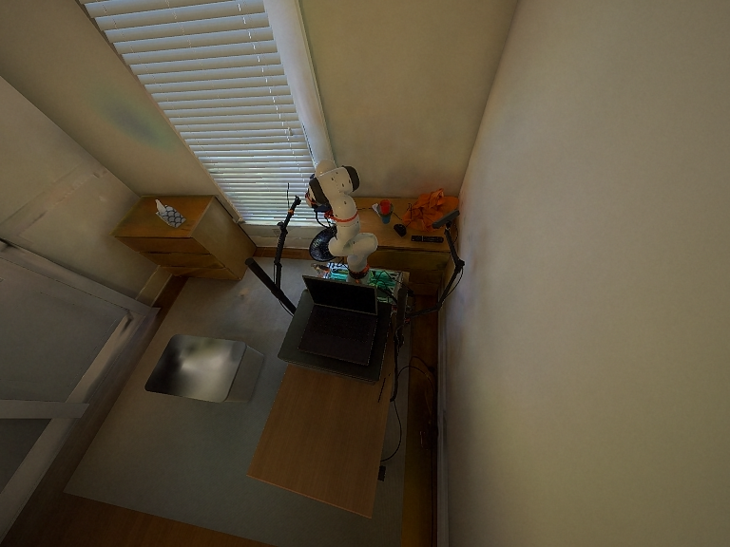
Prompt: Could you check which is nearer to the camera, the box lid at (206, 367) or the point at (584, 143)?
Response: The point at (584, 143)

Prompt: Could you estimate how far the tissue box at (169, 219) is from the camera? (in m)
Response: 1.88m

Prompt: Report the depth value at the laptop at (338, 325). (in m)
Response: 1.19m

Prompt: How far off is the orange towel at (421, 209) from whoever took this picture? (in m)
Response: 1.69m

